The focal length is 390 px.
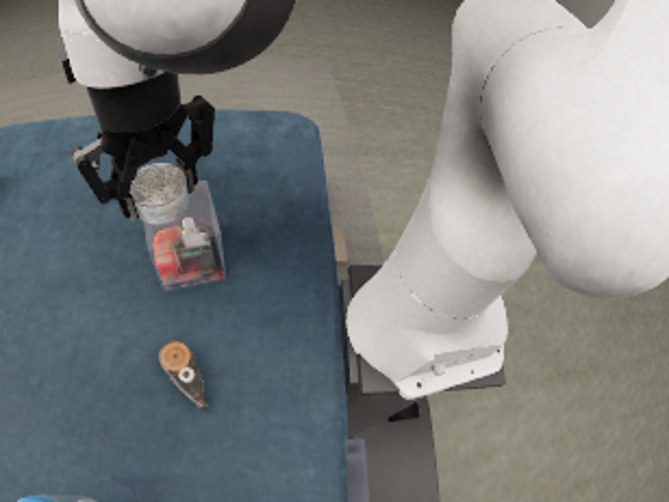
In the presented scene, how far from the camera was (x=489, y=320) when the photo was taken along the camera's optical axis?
40.0 cm

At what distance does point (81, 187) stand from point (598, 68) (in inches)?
25.39

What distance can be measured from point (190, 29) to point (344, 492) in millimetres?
422

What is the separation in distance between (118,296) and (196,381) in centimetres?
15.8

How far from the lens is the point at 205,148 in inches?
14.21

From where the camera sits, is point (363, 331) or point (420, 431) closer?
point (363, 331)

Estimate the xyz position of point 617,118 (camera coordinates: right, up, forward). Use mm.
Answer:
(124, 57, 131)

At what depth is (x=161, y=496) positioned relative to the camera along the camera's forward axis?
12.44 inches

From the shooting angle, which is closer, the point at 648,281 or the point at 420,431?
the point at 648,281

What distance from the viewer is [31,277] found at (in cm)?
41.6

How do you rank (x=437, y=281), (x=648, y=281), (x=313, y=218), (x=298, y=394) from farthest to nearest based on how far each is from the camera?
1. (x=313, y=218)
2. (x=298, y=394)
3. (x=437, y=281)
4. (x=648, y=281)

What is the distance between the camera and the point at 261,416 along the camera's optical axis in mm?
392

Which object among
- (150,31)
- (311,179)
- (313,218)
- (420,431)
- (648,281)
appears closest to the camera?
(150,31)

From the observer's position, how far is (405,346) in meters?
0.391

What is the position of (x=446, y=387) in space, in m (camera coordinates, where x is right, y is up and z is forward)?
(0.141, -0.161, 0.441)

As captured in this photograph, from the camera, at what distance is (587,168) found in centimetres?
13.9

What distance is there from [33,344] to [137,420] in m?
0.177

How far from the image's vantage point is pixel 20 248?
436 millimetres

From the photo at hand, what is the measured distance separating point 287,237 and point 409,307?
233 millimetres

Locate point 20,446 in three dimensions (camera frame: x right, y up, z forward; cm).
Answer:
(-34.9, -22.4, 29.5)

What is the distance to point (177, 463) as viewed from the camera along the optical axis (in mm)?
340

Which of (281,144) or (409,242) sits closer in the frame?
(409,242)

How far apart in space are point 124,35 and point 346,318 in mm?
415
